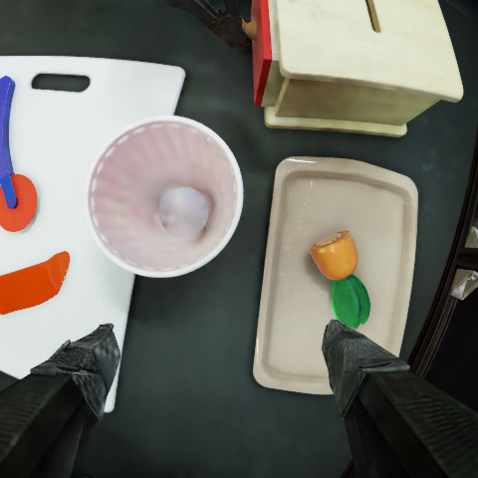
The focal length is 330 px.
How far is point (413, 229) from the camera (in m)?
0.291
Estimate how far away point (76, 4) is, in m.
0.304
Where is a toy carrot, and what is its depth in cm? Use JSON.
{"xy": [340, 267], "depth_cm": 26.6}
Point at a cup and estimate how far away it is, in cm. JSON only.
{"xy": [177, 209], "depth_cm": 30.1}
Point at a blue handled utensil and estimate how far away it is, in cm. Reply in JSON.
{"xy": [15, 192], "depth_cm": 28.8}
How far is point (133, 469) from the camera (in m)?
0.303
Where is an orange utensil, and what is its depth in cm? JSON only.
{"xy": [37, 288], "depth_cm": 29.2}
